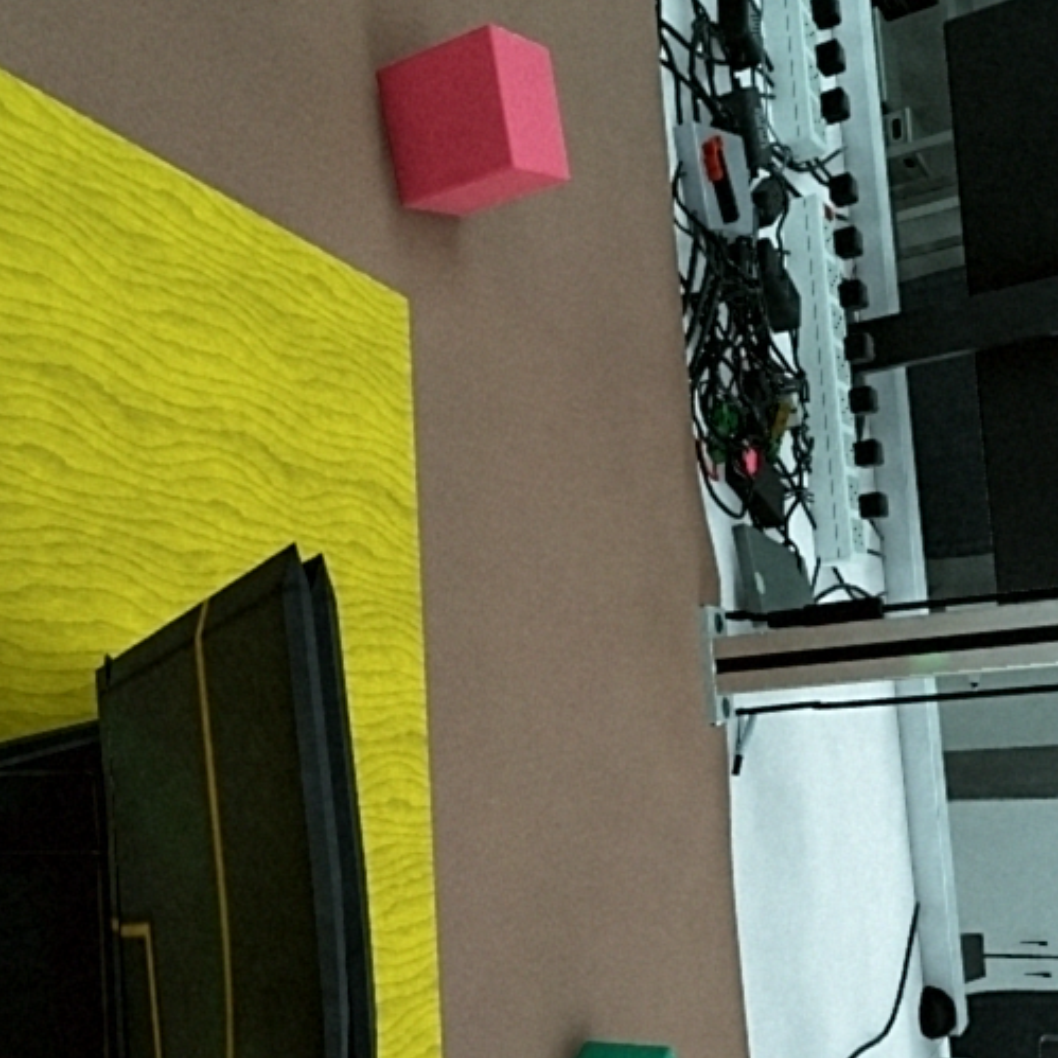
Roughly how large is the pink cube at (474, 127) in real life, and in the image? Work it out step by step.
True size ≈ 8.4 cm
Edge pixels: (457, 36), (489, 207)
Apparent size = √((489 − 457)² + (207 − 36)²) = 174 px
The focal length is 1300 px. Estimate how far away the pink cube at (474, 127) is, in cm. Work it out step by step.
Depth = focal length × true size ÷ apparent size = 1300 × 8.4 ÷ 174 = 62.8 cm
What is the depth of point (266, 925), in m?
0.173
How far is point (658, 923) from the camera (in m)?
0.811
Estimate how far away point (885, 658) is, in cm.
83.1
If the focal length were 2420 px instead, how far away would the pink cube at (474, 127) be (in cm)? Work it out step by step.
Depth = focal length × true size ÷ apparent size = 2420 × 8.4 ÷ 174 = 116.8 cm
